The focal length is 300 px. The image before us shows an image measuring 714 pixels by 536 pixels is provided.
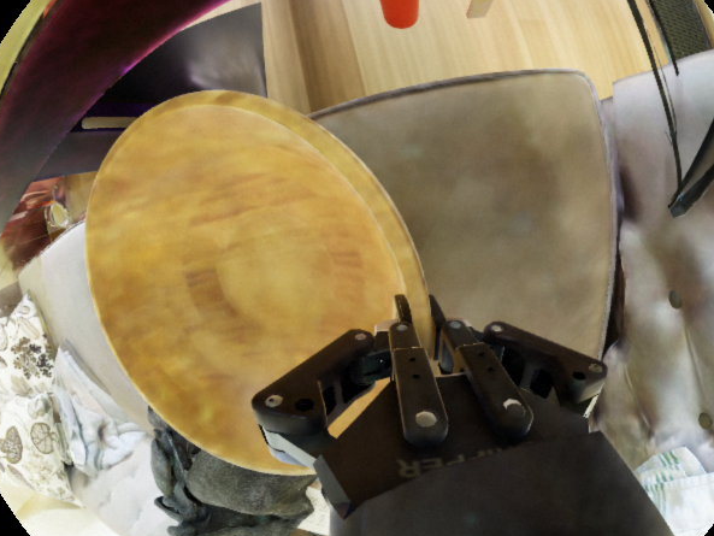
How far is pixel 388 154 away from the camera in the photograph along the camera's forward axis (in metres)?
0.262

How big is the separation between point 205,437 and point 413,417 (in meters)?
0.240

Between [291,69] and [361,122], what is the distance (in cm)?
60.3

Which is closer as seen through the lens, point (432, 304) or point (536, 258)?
point (432, 304)

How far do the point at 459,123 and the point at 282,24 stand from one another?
752mm

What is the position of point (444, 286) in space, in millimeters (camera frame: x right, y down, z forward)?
(88, 18, 289)

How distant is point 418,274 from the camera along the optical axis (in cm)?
12.1

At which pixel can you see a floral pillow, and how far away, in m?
(36, 324), 0.516 m

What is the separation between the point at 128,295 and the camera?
223 millimetres

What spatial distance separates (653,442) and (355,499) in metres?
0.371

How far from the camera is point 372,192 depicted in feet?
0.372

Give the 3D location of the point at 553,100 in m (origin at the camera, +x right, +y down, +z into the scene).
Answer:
(0.188, -0.163, 0.210)

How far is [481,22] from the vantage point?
541 mm

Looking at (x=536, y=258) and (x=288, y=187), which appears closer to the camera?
(x=288, y=187)

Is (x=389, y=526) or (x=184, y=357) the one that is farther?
(x=184, y=357)

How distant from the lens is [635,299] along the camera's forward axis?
0.224 metres

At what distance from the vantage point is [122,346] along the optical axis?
0.690ft

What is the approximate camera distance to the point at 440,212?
26.6cm
